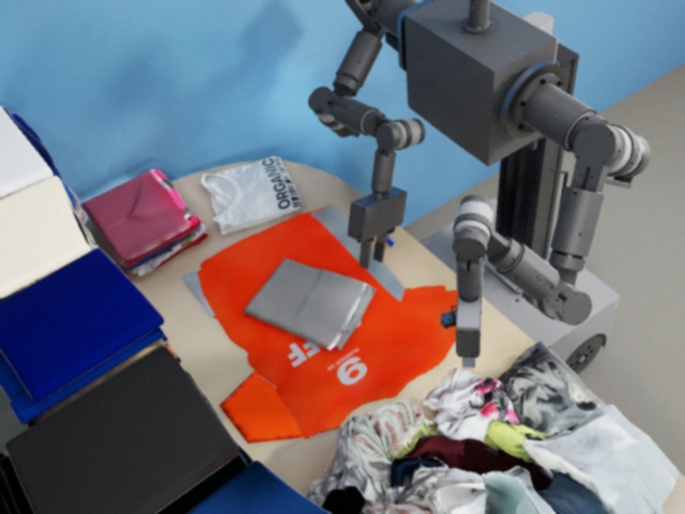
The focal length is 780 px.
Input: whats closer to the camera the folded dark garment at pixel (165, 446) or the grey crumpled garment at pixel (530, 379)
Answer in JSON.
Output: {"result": "folded dark garment"}
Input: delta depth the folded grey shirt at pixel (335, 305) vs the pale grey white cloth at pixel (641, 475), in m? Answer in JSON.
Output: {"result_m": 0.40}
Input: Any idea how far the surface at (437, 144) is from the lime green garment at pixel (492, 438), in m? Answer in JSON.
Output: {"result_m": 1.51}
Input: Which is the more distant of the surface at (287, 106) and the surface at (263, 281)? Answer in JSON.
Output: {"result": "surface at (287, 106)"}
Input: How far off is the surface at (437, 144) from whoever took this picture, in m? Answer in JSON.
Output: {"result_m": 2.80}
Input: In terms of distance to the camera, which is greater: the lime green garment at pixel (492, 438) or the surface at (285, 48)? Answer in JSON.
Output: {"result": "surface at (285, 48)"}
